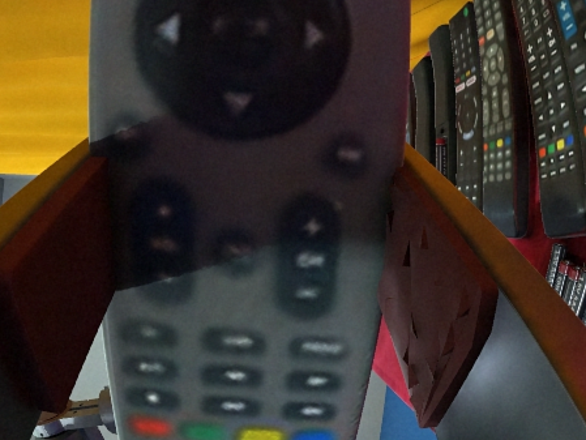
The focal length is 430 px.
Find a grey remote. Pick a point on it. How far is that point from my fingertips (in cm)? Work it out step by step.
Where the fingertips would meet: at (248, 192), depth: about 7.7 cm
Grey remote: at (238, 133), depth: about 6.0 cm
Forward = object depth - fingertip depth = 6.0 - 7.7 = -1.7 cm
Right of the fingertips: about -0.2 cm
Down from the fingertips: about -0.8 cm
Straight-line distance = sqrt(forward^2 + right^2 + down^2) = sqrt((-1.7)^2 + (-0.2)^2 + (-0.8)^2) = 1.9 cm
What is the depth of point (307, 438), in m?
0.07
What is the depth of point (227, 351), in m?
0.07
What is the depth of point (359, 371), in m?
0.07
